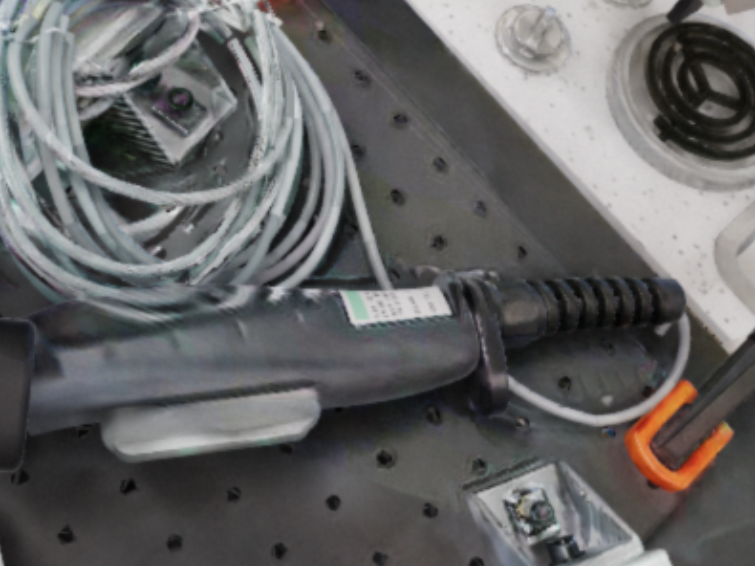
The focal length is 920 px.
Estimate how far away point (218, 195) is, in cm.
31.4
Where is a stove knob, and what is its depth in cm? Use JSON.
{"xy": [536, 39], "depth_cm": 58.6}
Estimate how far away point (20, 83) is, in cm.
29.1
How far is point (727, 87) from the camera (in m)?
0.621
